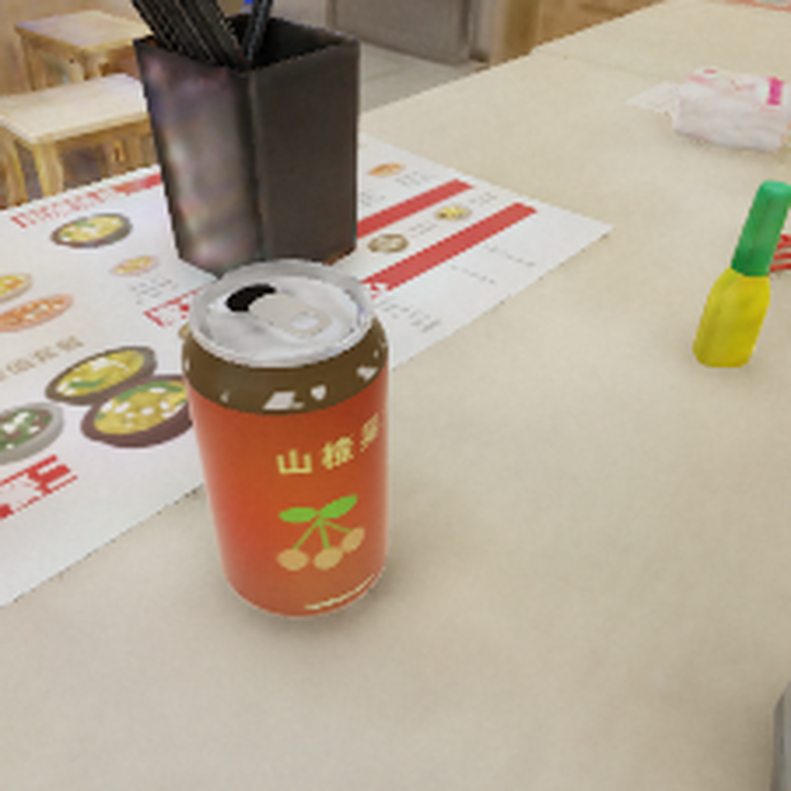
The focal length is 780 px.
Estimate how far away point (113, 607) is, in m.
0.276
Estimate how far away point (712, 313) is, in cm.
39.5
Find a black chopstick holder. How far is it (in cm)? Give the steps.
Pixel: (292, 117)
Endpoints: (158, 155), (360, 136)
Span in the image = √((360 - 158)² + (155 - 136)²) = 203 px
Real span ≈ 11.2 cm
Depth = focal length · real span / span in the image = 780 · 11.2 / 203 = 43.0 cm
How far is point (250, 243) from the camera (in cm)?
42.3
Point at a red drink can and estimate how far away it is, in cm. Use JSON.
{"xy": [302, 477], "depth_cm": 22.9}
